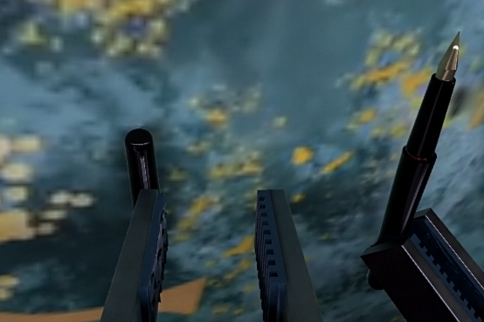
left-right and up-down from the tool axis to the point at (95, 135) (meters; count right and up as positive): -0.04, 0.02
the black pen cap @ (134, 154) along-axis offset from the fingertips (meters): 0.01
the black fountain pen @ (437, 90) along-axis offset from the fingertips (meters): 0.01
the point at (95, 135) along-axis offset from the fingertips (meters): 0.02
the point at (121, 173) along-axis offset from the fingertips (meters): 0.02
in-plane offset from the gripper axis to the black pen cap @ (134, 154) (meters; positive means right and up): -0.03, 0.02
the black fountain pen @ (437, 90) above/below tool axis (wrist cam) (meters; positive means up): 0.04
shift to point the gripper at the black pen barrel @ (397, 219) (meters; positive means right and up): 0.07, -0.01
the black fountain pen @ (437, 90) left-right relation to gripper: right
